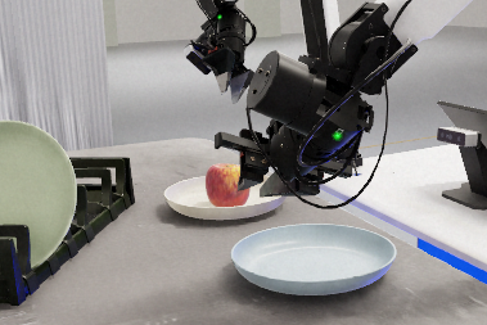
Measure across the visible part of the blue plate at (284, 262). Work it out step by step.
Real span ≈ 19.5 cm
Edges: (231, 259), (394, 259)
Span in the image = 394 - 231 = 163 px
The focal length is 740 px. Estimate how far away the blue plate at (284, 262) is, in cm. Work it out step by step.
Distance from the camera = focal length * real span / span in the image = 740 * 19.5 / 163 = 88.5 cm
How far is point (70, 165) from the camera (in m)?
0.880
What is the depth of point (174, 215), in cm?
112.7
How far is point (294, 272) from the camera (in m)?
0.878
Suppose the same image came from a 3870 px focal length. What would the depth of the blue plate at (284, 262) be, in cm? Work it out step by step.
Distance from the camera = focal length * real span / span in the image = 3870 * 19.5 / 163 = 463.0 cm
